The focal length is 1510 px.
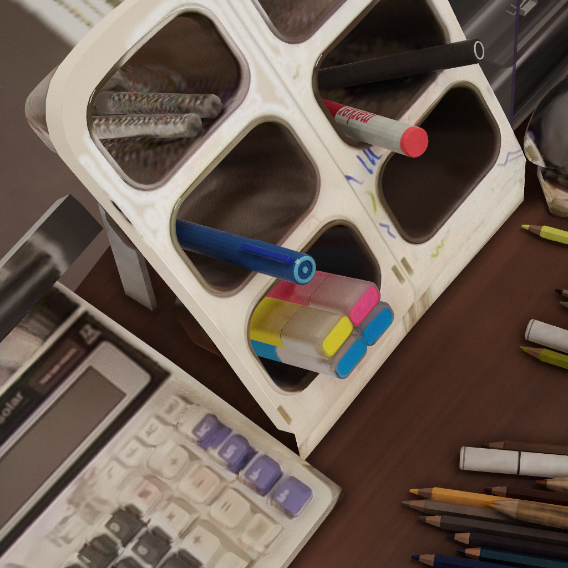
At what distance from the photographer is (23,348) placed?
767mm

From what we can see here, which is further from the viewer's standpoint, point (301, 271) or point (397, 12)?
point (397, 12)

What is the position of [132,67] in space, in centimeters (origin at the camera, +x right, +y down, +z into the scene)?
(-7.4, -10.6, 74.2)

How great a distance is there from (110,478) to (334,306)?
0.138 meters

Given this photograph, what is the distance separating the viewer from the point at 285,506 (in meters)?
0.730

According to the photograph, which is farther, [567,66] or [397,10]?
[567,66]

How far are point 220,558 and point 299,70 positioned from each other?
23.4 cm

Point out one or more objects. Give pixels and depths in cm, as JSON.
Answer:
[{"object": "dark purple coloured pencil", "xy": [510, 542], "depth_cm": 71.8}, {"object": "olive coloured pencil", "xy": [544, 356], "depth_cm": 77.4}, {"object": "bark pencil", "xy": [527, 511], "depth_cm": 71.7}, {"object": "grey marker", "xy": [355, 127], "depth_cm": 73.4}, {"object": "yellow-orange coloured pencil", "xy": [461, 497], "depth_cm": 73.3}]

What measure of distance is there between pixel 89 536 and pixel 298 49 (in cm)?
25.1

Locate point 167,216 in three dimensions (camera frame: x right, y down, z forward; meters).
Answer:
(-0.052, -0.030, 0.675)

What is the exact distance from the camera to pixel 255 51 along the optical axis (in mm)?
696

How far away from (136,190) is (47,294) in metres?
0.138

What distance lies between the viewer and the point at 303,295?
743 mm

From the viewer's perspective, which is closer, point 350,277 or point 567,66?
point 350,277

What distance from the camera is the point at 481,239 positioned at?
81.5 cm

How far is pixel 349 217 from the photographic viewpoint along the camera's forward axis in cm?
74.0

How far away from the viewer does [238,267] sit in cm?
71.2

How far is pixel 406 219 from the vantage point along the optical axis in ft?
2.612
